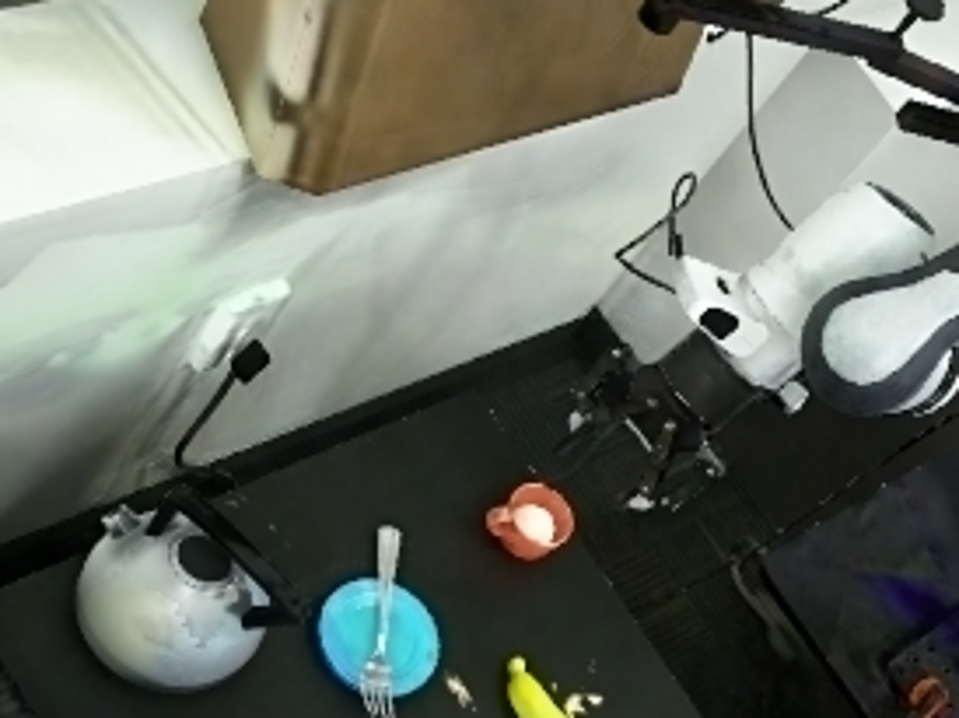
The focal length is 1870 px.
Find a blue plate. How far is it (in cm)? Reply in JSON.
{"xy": [337, 635], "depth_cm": 144.1}
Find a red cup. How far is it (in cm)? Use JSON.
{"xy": [502, 520], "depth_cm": 154.4}
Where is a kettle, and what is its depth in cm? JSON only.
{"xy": [159, 586], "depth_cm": 130.7}
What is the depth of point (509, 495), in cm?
161.2
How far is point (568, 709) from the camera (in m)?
1.53
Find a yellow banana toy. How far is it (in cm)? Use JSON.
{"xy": [540, 709], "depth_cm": 148.2}
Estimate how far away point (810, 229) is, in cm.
145.5
